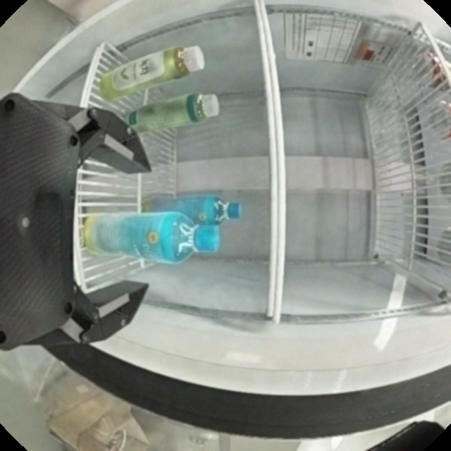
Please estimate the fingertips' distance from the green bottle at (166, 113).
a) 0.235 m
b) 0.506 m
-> a
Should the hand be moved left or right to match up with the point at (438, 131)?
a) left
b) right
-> b
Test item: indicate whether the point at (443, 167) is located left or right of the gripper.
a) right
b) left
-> a
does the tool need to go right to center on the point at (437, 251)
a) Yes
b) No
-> a
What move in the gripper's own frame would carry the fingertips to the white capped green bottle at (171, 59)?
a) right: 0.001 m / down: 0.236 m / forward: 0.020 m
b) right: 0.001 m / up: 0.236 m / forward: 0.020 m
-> b
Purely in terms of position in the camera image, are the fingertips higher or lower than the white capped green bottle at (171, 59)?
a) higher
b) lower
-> b
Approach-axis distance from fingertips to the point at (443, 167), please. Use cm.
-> 1.9 cm
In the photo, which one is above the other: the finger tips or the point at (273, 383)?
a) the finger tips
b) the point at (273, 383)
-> a
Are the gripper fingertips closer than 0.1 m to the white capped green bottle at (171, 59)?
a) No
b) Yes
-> a
